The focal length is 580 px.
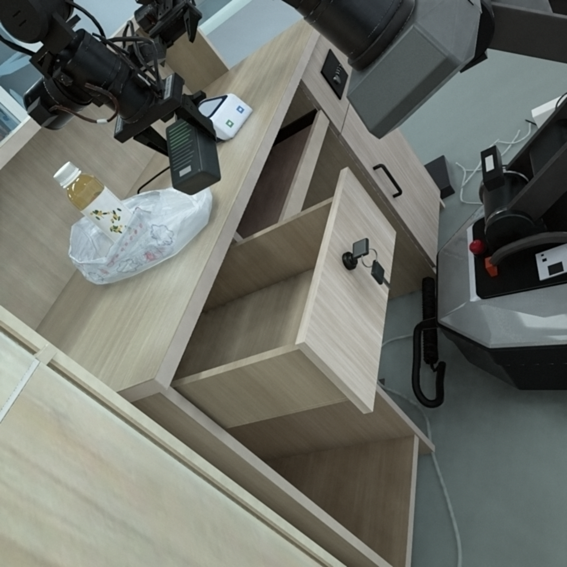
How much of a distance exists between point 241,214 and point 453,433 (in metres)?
0.70

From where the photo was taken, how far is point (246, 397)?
70.7 cm

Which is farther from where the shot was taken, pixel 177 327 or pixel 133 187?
pixel 133 187

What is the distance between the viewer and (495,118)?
1996 millimetres

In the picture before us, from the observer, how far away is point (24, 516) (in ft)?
1.79

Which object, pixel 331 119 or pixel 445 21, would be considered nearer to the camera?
pixel 445 21

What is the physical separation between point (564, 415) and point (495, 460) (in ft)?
0.52

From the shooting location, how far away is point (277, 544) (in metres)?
0.79

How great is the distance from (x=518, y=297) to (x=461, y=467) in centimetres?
37.3

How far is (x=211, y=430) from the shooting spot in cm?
75.1

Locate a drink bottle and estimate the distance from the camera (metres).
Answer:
[109, 211], 1.005 metres

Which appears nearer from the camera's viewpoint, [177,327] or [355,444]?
[177,327]

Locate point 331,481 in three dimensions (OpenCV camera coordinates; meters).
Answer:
(0.104, 0.431, 1.256)

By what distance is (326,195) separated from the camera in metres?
1.47

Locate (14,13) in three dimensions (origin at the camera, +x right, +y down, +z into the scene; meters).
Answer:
(-0.285, -0.286, 0.611)

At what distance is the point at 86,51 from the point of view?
2.116 feet

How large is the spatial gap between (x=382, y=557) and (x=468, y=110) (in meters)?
1.67

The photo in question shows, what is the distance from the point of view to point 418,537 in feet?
3.71
